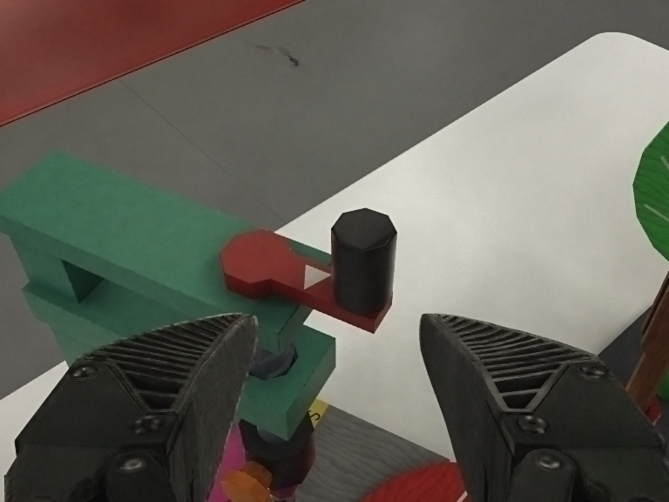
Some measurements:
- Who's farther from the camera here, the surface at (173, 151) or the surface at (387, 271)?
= surface at (173, 151)
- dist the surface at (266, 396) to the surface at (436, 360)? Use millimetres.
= 116
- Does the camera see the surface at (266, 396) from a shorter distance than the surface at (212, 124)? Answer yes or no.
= Yes
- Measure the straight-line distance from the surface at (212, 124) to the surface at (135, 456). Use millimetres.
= 2056
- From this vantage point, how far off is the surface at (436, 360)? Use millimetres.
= 177
